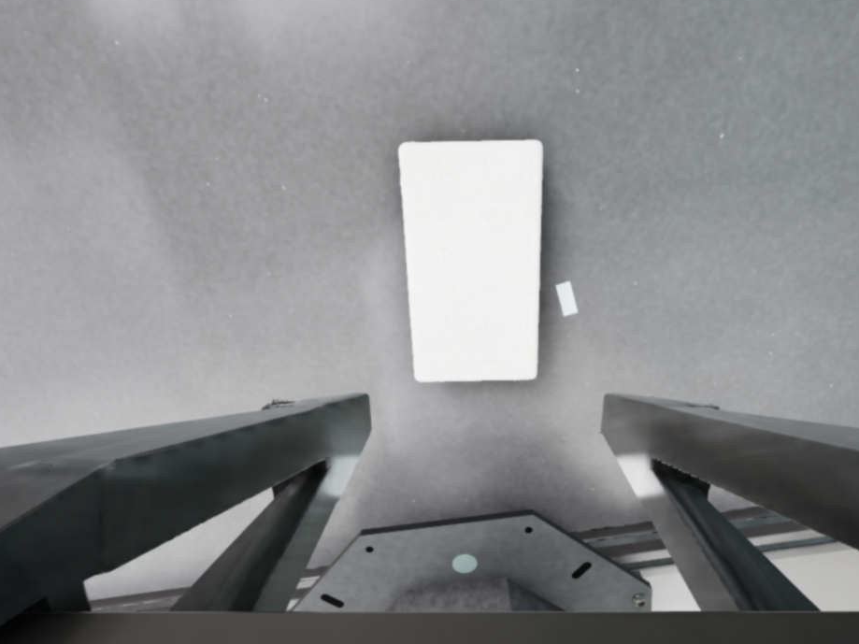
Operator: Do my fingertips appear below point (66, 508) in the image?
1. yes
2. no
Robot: 2. no
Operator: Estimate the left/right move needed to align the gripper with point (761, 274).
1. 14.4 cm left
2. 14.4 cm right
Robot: 2. 14.4 cm right
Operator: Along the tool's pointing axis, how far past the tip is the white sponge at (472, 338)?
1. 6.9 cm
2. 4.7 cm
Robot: 1. 6.9 cm
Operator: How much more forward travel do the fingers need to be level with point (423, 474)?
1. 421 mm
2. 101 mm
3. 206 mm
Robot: 2. 101 mm
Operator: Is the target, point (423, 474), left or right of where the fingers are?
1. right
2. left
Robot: 2. left
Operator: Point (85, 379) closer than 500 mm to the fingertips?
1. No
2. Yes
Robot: 2. Yes
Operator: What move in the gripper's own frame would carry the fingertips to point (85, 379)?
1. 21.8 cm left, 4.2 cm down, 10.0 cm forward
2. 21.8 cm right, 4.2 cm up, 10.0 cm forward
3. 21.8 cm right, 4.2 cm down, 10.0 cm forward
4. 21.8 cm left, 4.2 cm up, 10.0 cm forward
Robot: 1. 21.8 cm left, 4.2 cm down, 10.0 cm forward
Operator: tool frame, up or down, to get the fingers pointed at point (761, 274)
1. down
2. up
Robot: 2. up
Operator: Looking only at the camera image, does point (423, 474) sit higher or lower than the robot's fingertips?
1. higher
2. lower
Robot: 2. lower
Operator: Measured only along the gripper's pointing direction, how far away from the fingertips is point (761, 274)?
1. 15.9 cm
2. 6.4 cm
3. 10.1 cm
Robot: 3. 10.1 cm
